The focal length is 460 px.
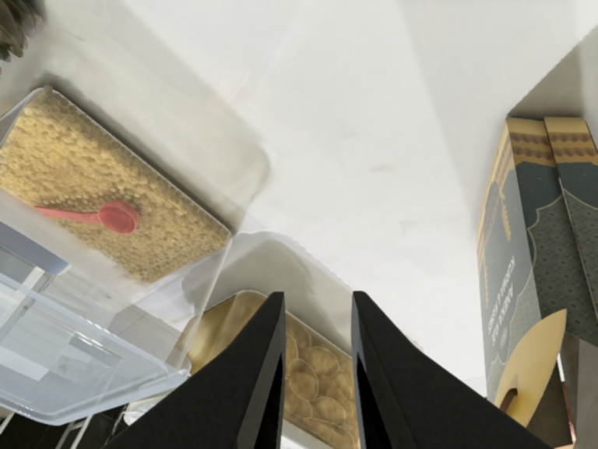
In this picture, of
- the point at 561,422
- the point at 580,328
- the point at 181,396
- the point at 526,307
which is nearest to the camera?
the point at 181,396

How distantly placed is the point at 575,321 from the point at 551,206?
7.0 cm

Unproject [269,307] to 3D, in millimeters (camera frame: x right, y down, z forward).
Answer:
(-6, 18, 101)

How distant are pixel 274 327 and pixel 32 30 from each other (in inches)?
12.65

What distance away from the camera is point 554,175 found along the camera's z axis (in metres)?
0.254

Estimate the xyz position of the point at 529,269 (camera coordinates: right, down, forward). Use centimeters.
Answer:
(10.5, 2.1, 21.2)

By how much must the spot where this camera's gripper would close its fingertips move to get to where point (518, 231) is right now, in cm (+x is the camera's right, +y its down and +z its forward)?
(10.7, -1.8, 11.8)

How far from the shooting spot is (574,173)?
0.817 ft

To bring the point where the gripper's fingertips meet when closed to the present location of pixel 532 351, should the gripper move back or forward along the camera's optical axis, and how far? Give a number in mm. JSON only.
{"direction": "forward", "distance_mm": 77}

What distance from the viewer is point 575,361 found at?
26.6cm

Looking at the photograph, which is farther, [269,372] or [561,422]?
[561,422]

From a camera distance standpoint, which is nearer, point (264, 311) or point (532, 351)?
point (264, 311)

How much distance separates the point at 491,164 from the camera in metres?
0.321

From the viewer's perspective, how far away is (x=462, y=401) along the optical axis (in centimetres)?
6.3

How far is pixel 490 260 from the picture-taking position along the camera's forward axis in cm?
29.5

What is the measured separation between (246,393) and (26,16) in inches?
13.30

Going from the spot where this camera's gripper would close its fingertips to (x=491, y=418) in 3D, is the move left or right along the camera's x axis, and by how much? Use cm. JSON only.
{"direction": "right", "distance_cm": 1.9}

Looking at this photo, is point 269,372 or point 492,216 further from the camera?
point 492,216

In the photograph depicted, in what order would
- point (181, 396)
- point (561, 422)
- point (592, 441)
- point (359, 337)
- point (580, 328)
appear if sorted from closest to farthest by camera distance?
point (181, 396)
point (359, 337)
point (580, 328)
point (592, 441)
point (561, 422)

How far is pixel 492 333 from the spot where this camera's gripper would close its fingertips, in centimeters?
19.5

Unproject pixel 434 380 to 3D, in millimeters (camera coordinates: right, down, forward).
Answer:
(20, 23, 69)

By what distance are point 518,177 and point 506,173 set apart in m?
0.024

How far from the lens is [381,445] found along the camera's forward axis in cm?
9.4

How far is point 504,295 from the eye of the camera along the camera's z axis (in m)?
0.251

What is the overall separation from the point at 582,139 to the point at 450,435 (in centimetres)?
27.0

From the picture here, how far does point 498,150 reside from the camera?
0.303 meters
